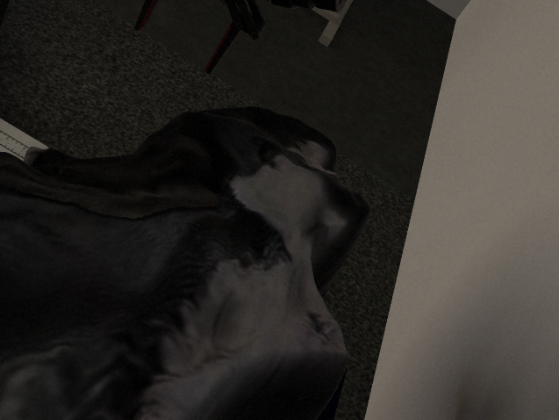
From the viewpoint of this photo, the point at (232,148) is 104 centimetres away.
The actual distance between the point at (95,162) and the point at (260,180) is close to 20 centimetres.
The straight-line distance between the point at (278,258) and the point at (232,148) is 19 centimetres.
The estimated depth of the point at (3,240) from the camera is 74 centimetres.
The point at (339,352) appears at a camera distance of 92 centimetres.
